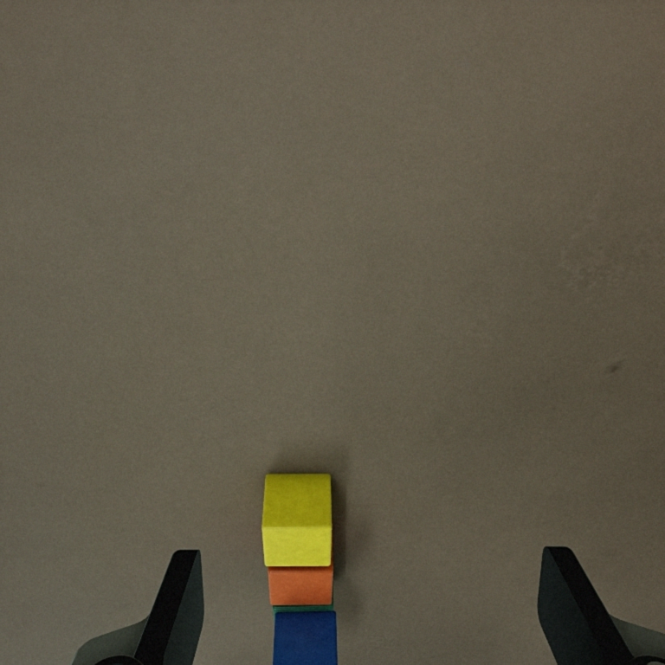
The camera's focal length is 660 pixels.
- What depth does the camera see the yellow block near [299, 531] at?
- approx. 47.2 cm
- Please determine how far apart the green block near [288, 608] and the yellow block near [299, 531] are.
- approx. 10.6 cm
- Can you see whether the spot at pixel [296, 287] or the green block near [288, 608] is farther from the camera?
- the green block near [288, 608]
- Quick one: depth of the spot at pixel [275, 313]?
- approx. 41.3 cm
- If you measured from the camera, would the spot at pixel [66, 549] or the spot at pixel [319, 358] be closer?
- the spot at pixel [319, 358]
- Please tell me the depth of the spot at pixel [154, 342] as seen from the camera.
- approx. 42.6 cm
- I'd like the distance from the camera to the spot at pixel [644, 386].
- approx. 45.9 cm
